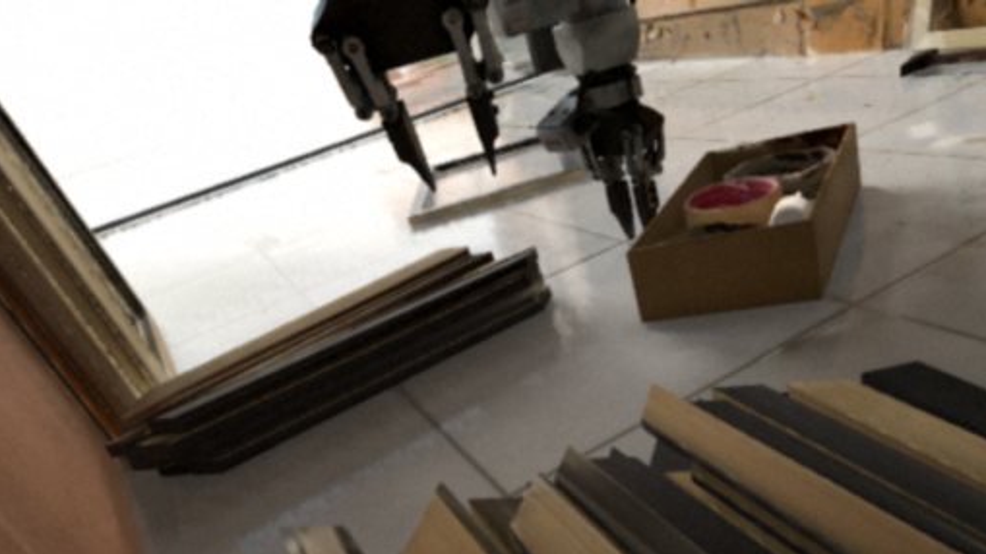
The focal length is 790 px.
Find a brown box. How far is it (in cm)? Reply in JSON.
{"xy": [781, 252], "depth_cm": 58.7}
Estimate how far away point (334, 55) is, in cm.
39.5
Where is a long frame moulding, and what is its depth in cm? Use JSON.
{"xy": [512, 268], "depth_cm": 70.0}
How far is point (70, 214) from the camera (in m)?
0.932
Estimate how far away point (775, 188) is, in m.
0.685
